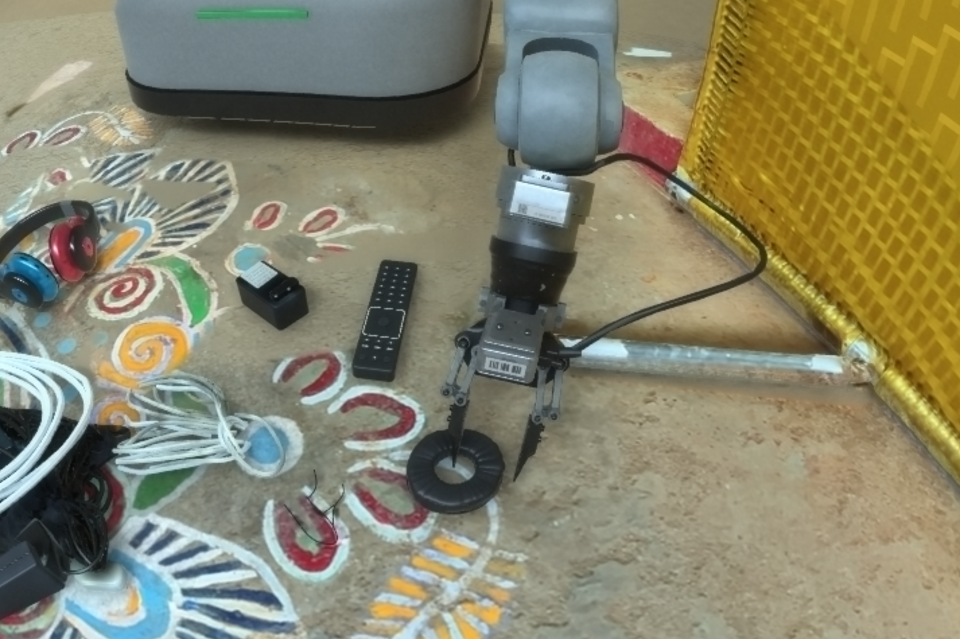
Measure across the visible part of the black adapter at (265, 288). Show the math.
Actual size ~ 8.1 cm
Endpoints: (243, 272), (303, 316)
Size in pixels = sqrt((303 - 243)**2 + (316 - 272)**2) = 74 px
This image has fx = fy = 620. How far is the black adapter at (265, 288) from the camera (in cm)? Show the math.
Distance from the camera = focal length * actual size / size in pixels = 620 * 8.1 / 74 = 67.9 cm
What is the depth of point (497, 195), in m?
0.462
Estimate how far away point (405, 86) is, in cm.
79.7
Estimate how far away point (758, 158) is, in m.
0.638
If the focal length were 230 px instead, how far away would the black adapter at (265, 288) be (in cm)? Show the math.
Distance from the camera = focal length * actual size / size in pixels = 230 * 8.1 / 74 = 25.2 cm
